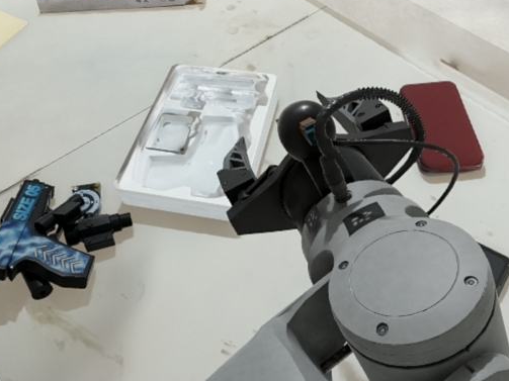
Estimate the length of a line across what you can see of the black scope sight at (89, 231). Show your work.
Actual size ≈ 7.6 cm
Opposite edges: (64, 238), (132, 221)
Size in pixels = √((132 − 64)² + (238 − 221)²) = 70 px
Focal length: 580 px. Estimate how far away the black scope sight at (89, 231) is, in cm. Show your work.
Distance = focal length × actual size / size in pixels = 580 × 7.6 / 70 = 63.0 cm
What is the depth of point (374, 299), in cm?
26.5
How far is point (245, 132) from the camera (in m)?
0.76
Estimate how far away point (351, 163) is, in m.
0.39
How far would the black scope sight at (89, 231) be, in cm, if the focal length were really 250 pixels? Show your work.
Distance = focal length × actual size / size in pixels = 250 × 7.6 / 70 = 27.1 cm
